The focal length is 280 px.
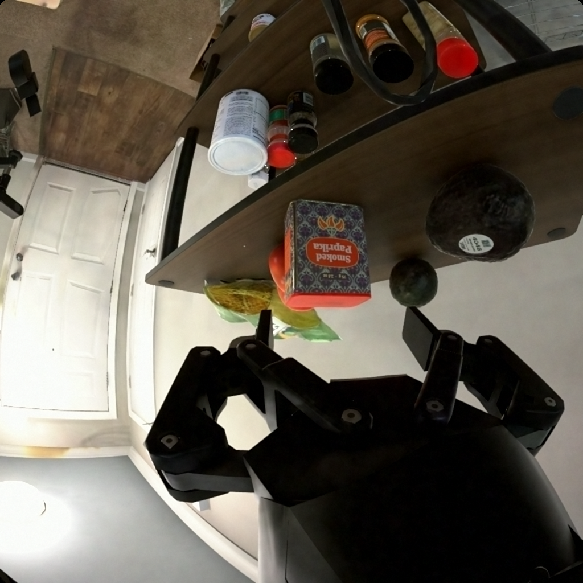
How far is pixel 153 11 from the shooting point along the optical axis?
773 millimetres

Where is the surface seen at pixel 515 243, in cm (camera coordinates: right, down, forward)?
(13.7, -2.9, 13.2)

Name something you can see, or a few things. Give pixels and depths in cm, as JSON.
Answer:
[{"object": "white container", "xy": [243, 115], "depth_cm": 41.0}, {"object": "spice box", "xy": [312, 242], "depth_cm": 20.8}, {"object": "avocado", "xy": [487, 225], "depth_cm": 13.4}]

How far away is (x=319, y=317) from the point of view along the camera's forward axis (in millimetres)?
449

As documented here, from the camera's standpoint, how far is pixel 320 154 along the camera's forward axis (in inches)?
6.74

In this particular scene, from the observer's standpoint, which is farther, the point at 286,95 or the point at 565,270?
the point at 286,95

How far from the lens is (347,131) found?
548 mm

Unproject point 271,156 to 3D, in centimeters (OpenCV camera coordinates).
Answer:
(-3.5, -23.8, 45.9)

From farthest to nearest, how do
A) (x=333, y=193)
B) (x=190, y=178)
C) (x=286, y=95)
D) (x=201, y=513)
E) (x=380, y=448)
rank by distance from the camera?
(x=190, y=178)
(x=201, y=513)
(x=286, y=95)
(x=333, y=193)
(x=380, y=448)

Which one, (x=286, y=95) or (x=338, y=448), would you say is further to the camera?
(x=286, y=95)

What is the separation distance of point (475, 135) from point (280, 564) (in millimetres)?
206

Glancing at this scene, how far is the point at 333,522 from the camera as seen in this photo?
3.3cm

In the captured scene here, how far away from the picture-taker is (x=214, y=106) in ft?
1.531

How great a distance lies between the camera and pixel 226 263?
36.2 cm

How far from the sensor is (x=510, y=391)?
91 mm

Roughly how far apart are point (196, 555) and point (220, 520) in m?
0.198

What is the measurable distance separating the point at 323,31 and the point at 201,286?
47.9cm
